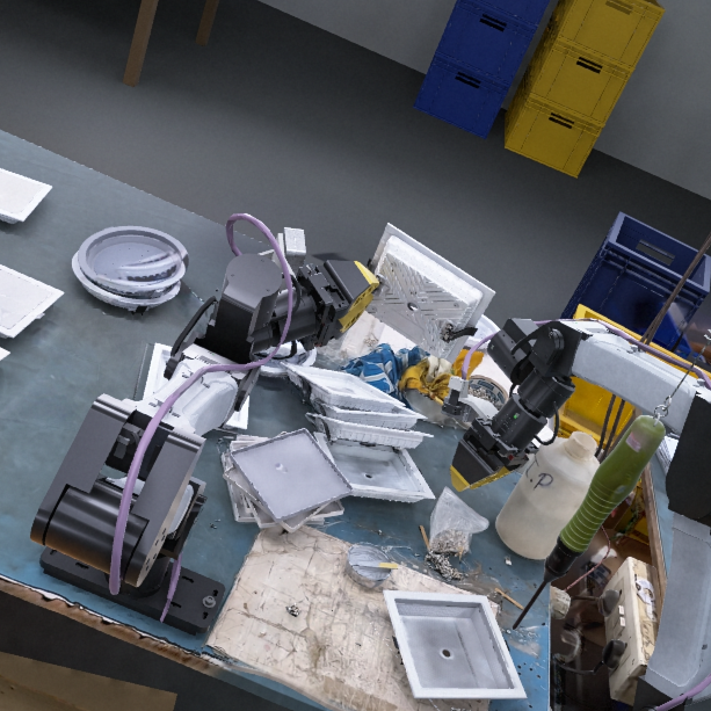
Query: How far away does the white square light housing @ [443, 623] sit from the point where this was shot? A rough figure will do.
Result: around 1.1 metres
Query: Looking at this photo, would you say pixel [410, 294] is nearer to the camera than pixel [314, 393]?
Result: yes
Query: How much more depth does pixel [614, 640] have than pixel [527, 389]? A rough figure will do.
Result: around 0.2 metres
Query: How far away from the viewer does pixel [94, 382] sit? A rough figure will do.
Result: around 1.3 metres
